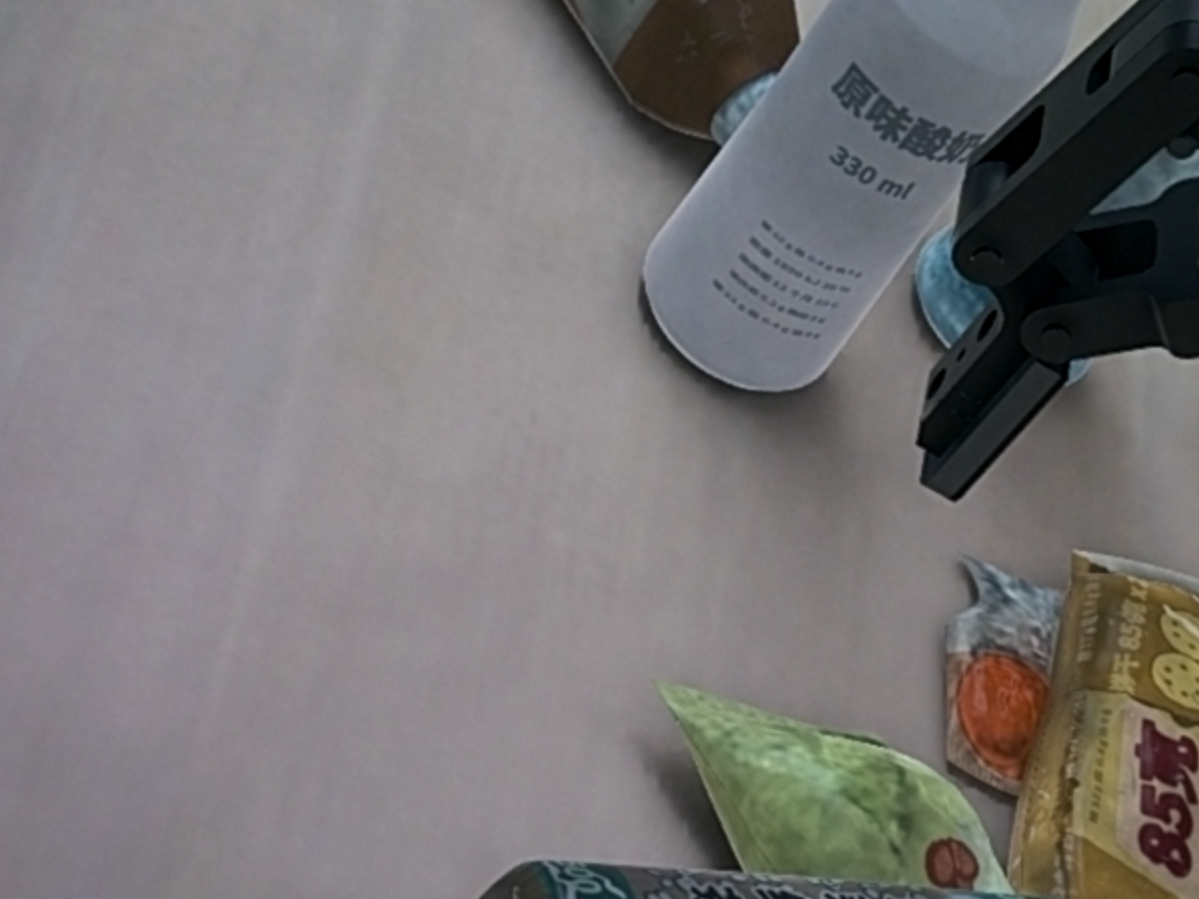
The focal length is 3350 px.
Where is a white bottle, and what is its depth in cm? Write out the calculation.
Location: (826, 230)
Opposite edges: (780, 72), (952, 196)
Size in the image = √((952 − 780)² + (196 − 72)²) = 212 px
Physical size ≈ 6.3 cm
Distance from the camera = focal length × physical size ÷ size in the image = 3350 × 6.3 ÷ 212 = 99.6 cm
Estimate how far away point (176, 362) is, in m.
0.94
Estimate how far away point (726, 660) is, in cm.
97.5
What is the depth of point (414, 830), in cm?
87.9
